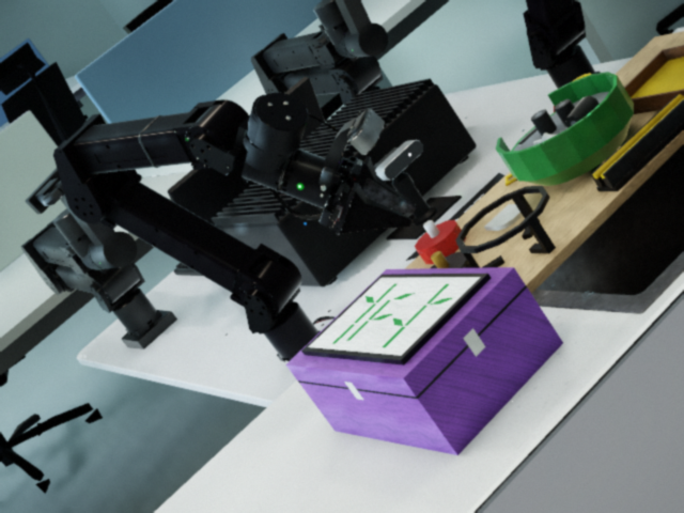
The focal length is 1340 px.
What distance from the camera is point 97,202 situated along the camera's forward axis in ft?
5.728

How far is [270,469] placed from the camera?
1.414 m

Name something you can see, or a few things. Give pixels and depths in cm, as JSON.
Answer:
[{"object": "white slab", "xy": [509, 219], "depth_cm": 155.4}, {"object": "trivet", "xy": [535, 229], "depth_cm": 141.0}, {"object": "chest", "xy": [415, 393], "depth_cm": 118.1}, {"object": "lid", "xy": [435, 241], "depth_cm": 158.8}, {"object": "white panel", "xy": [373, 337], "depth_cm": 127.8}, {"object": "black cylinder", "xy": [544, 126], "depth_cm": 158.4}]

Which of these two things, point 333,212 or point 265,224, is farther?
point 265,224

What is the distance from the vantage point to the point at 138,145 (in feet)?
5.446

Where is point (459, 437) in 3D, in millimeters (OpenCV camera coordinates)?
(105, 163, 1203)

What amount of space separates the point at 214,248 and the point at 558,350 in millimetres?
612

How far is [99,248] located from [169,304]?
0.316m

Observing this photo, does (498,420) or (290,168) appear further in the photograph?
(290,168)

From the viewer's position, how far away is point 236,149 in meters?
1.579

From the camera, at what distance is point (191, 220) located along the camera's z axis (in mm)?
1759

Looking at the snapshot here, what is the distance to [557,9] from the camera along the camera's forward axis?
1.916 meters

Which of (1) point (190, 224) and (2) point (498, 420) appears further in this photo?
(1) point (190, 224)

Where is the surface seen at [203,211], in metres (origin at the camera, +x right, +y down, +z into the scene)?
(-0.234, -0.077, 2.269)

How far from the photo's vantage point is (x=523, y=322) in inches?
48.84

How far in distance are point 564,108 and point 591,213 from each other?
0.562 ft

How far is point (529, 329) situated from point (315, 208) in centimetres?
75.3

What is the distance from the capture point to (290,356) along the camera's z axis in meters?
1.772
